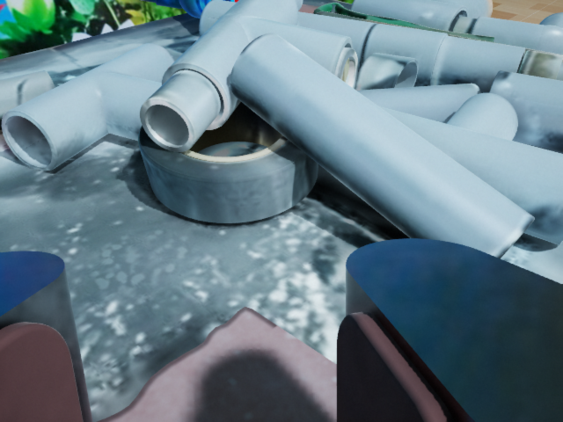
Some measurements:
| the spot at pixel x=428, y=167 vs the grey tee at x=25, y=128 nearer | spot at pixel x=428, y=167 |
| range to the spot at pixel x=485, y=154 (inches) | 6.0 |
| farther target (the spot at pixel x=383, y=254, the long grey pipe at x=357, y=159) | long grey pipe at x=357, y=159 |
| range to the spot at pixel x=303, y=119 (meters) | 0.150 |
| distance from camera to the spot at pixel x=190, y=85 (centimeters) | 15.9 |
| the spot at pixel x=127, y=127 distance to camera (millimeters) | 200 |
